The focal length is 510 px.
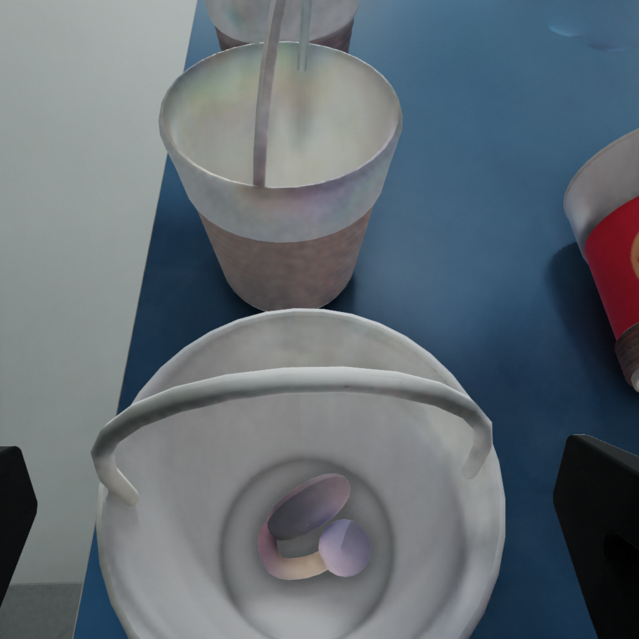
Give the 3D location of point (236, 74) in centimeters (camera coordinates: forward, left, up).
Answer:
(17.8, 2.9, 8.5)

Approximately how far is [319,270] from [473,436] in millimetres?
104

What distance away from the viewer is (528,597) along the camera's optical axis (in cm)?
15.2

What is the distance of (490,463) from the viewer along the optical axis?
96 millimetres

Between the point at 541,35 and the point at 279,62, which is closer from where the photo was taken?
the point at 279,62

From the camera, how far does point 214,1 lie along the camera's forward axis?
0.21 m

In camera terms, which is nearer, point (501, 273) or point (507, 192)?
point (501, 273)

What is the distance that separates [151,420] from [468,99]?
0.28 meters

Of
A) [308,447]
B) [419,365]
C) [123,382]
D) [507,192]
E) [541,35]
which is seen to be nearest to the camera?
[419,365]

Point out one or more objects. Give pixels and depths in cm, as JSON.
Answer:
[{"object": "cup basket", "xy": [263, 148], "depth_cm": 12.9}]

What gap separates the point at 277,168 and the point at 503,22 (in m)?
0.22

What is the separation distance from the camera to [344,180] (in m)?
0.14

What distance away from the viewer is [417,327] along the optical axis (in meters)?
0.20

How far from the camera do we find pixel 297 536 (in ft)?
0.49

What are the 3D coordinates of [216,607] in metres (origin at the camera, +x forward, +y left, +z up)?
(0.128, 0.026, -0.072)

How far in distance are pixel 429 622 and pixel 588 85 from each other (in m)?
0.31

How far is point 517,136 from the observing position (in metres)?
0.27

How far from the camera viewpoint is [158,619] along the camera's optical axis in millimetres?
89
